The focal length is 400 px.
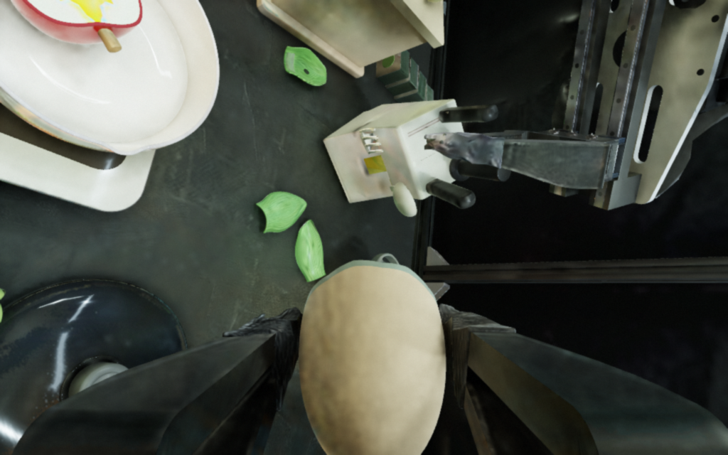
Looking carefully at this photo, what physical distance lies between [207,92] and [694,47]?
0.243 m

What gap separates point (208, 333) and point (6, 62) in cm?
19.3

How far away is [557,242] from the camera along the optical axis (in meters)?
0.469

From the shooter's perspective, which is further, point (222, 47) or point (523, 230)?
point (523, 230)

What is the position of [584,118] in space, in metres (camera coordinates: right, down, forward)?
(0.114, -0.056, 0.206)

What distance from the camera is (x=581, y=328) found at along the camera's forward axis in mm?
427

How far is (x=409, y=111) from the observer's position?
37.1 cm

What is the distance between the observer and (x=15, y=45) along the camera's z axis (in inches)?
7.16

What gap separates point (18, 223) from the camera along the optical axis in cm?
20.7

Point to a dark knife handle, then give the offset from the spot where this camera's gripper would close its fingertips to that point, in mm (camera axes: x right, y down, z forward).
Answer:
(466,116), offset (80, -119, 187)

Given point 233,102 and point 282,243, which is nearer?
point 233,102

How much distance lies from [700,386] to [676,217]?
16.3 cm

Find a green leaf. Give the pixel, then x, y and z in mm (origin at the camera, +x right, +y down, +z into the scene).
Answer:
(317, 71), at (-48, -160, 410)

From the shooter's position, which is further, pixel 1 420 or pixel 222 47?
pixel 222 47

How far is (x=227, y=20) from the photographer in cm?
32.6

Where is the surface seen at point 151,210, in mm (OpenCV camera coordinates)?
(-140, -11, 264)

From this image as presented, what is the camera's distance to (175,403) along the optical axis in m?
0.061

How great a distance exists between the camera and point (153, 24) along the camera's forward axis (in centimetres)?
23.3

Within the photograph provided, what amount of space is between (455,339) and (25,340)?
0.689 feet
